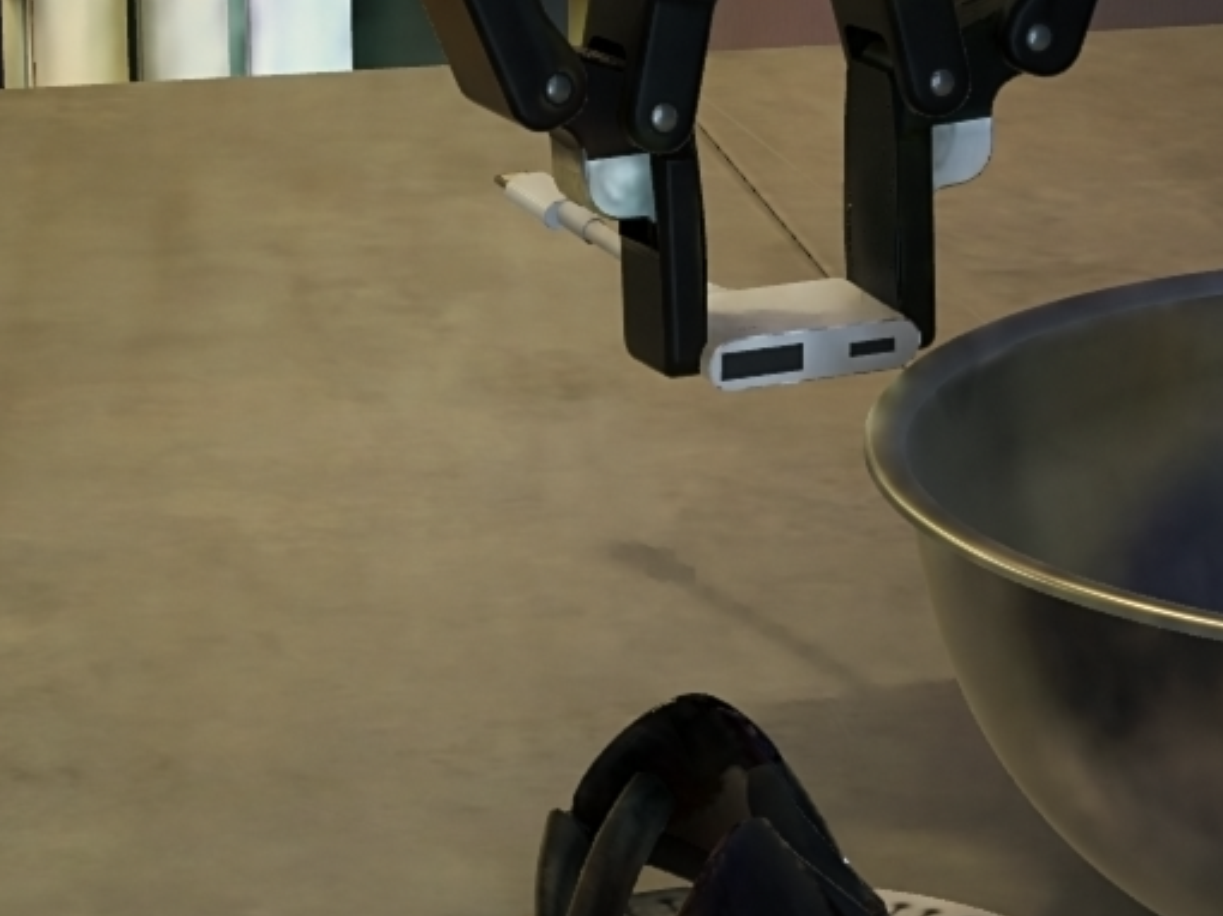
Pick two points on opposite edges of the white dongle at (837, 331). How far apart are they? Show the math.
Actual span ≈ 3.6 cm
Opposite edges: (707, 337), (917, 328)
Span in pixels = √((917 - 707)² + (337 - 328)²) = 210 px
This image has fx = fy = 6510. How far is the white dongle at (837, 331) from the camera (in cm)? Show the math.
Distance = focal length · actual span / span in pixels = 6510 · 3.6 / 210 = 111.6 cm
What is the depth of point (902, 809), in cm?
104.5
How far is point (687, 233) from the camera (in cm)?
105.8
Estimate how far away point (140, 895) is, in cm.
100.9
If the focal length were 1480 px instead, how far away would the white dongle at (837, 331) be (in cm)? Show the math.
Distance = focal length · actual span / span in pixels = 1480 · 3.6 / 210 = 25.4 cm
